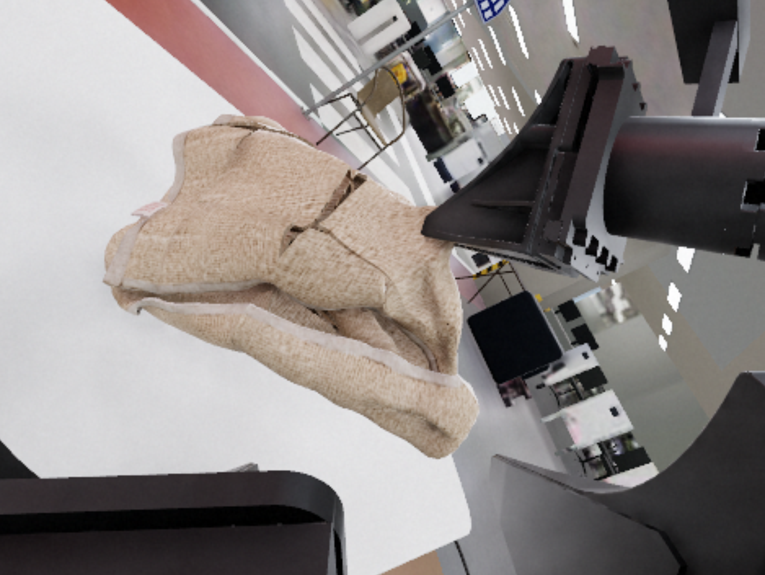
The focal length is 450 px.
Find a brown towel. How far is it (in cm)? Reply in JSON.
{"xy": [229, 260], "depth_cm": 26.5}
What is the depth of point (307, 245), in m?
0.251
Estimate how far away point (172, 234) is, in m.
0.279
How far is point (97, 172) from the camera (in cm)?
38.6
